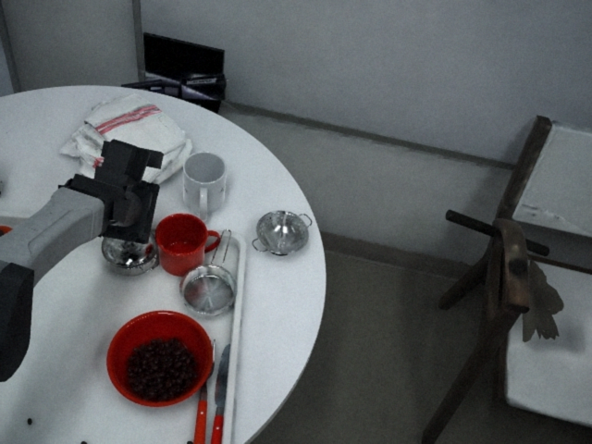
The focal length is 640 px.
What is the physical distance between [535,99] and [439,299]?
78.3 cm

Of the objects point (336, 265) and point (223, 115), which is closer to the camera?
point (223, 115)

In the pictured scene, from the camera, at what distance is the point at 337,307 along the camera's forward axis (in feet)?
6.592

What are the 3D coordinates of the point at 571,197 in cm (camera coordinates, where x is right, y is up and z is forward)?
(68.7, 6.1, 160.0)

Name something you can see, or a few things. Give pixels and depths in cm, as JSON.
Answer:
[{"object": "small steel pot", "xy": [153, 257], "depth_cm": 112.8}, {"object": "round silver cookware", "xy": [198, 288], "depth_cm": 114.6}, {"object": "red mug", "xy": [188, 244], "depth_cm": 119.9}, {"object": "steel colander", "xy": [268, 230], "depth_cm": 123.5}, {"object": "red bowl", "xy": [118, 362], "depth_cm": 101.5}]

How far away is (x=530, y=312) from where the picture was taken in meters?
1.586

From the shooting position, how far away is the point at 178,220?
3.770ft

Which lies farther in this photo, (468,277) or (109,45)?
(468,277)

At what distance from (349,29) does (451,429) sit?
1134 millimetres

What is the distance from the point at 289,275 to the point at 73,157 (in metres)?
0.505

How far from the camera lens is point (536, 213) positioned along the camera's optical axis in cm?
163.6

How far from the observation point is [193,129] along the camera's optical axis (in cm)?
138.8

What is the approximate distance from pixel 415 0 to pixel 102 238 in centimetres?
82.0

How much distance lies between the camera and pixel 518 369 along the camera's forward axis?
4.884ft

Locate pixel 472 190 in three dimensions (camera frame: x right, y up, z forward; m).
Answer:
(0.496, 0.090, 1.803)

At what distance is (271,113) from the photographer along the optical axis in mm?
1689

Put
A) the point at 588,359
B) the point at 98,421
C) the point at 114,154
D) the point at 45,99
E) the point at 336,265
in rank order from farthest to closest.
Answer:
the point at 336,265 → the point at 588,359 → the point at 45,99 → the point at 98,421 → the point at 114,154

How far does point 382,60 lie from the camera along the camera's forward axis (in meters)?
1.509
